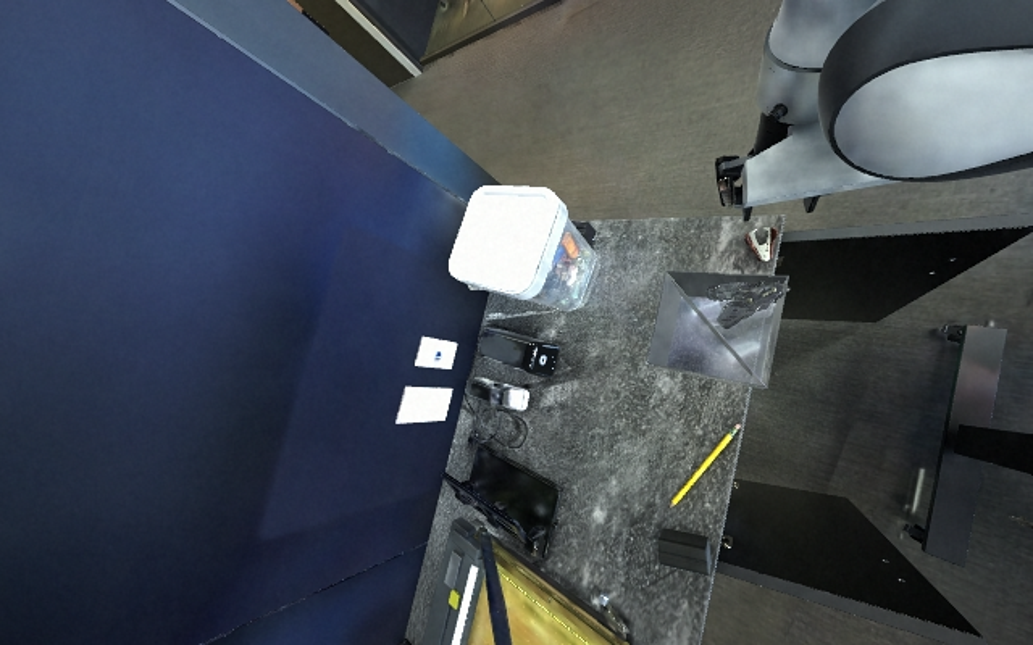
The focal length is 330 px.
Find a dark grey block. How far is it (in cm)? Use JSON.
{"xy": [691, 549], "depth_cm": 51.0}
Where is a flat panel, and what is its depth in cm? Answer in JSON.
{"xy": [828, 268], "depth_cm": 67.5}
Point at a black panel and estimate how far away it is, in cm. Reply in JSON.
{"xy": [865, 576], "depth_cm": 53.9}
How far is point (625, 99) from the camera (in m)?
1.767
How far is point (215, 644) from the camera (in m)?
0.533
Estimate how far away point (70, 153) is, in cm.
35.5
